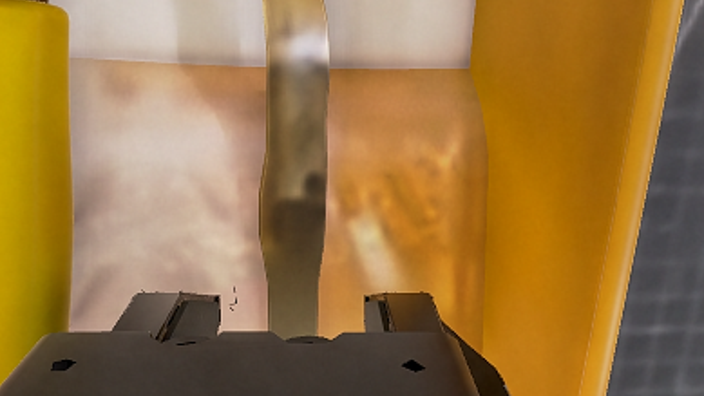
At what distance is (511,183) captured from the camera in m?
0.145

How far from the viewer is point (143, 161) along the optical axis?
13.8 cm

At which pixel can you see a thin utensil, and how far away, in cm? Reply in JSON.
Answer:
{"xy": [297, 120], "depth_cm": 13.5}

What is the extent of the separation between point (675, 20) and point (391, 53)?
56 mm

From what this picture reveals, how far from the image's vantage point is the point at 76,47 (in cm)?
13.8

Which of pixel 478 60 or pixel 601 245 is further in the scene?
pixel 478 60

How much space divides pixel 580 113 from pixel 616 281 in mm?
29

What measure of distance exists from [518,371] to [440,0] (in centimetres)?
7.7

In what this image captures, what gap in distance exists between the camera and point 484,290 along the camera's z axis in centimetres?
15.6

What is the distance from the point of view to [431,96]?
0.151 metres

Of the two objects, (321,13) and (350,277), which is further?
(350,277)

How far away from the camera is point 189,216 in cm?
14.1

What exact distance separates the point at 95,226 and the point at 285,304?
4.0cm

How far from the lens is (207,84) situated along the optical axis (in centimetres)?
14.3

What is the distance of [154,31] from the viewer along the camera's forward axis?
0.460ft

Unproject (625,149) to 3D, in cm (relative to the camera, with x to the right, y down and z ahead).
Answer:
(4.4, -0.8, 11.9)

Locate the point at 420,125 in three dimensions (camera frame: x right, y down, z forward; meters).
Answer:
(0.014, -0.015, 0.149)
